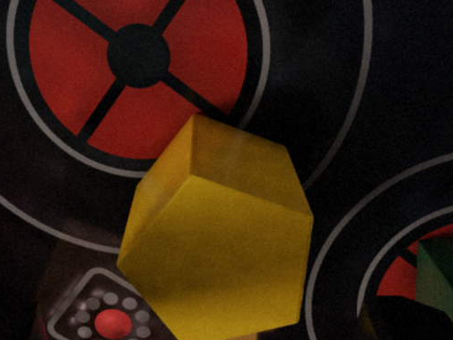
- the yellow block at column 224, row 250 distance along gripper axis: 0.6 inches.
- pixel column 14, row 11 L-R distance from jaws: Left by 1.7 inches.
